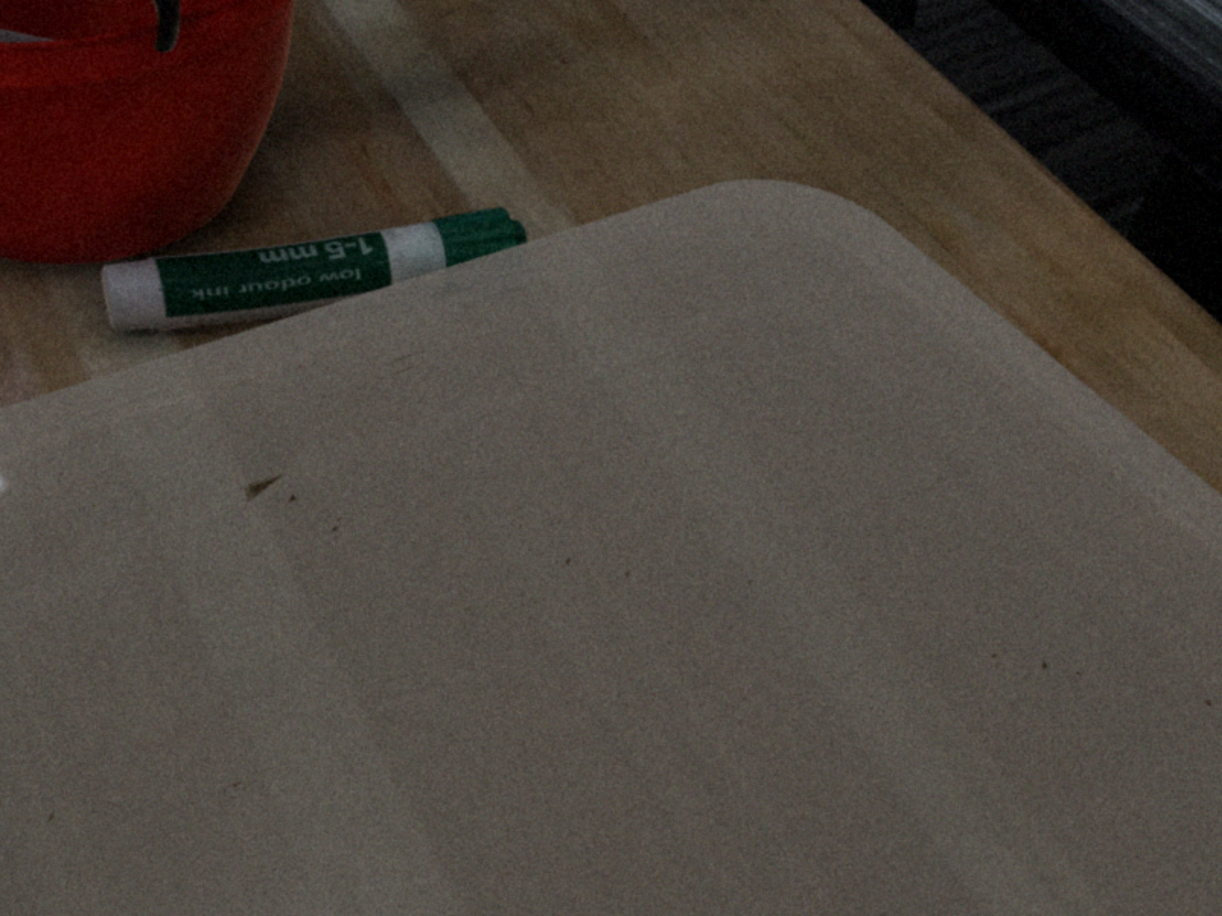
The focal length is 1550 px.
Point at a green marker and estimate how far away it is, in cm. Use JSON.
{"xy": [244, 295], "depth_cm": 42.8}
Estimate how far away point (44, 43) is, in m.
0.372
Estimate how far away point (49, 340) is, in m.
0.423
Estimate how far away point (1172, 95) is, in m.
0.689
